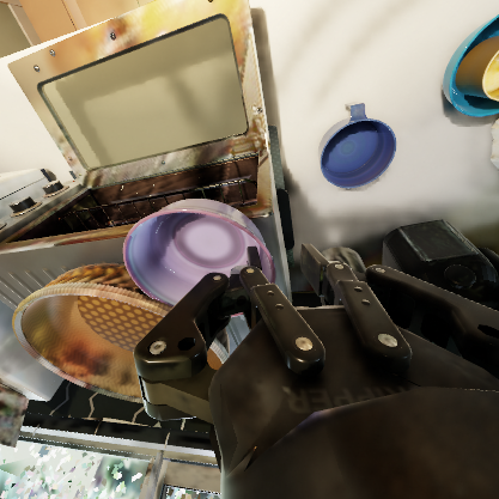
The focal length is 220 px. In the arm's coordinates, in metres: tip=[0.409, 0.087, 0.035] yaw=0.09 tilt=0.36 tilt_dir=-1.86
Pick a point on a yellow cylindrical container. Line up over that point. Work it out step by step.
Yellow cylindrical container: pixel (484, 72)
Spot straight below the gripper: (276, 232)
Gap right in the image ≈ 0.246 m
Gap up in the image ≈ 0.100 m
Image right, in the arm's axes = (cos(yaw), sin(yaw)) = (cos(0.09), sin(0.09)) = (0.996, 0.090)
Image up, in the arm's axes = (-sin(yaw), cos(yaw)) = (-0.090, 0.996)
Move = gap right × image right + gap up × image up = 0.246 × (0.996, 0.090) + 0.100 × (-0.090, 0.996) = (0.236, 0.122) m
Goal = tip + move = (0.409, 0.087) + (0.236, 0.122) = (0.645, 0.209) m
Distance to move = √(0.236² + 0.122²) = 0.266 m
Already lined up (within 0.02 m)? 0.266 ≥ 0.02, so no
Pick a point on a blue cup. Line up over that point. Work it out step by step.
Blue cup: pixel (375, 144)
Spot straight below the gripper: (276, 232)
Gap right in the image ≈ 0.175 m
Gap up in the image ≈ 0.004 m
Image right, in the arm's axes = (cos(yaw), sin(yaw)) = (cos(0.09), sin(0.09)) = (0.996, 0.090)
Image up, in the arm's axes = (-sin(yaw), cos(yaw)) = (-0.090, 0.996)
Move = gap right × image right + gap up × image up = 0.175 × (0.996, 0.090) + 0.004 × (-0.090, 0.996) = (0.174, 0.020) m
Goal = tip + move = (0.409, 0.087) + (0.174, 0.020) = (0.583, 0.107) m
Distance to move = √(0.174² + 0.020²) = 0.175 m
Already lined up (within 0.02 m)? 0.175 ≥ 0.02, so no
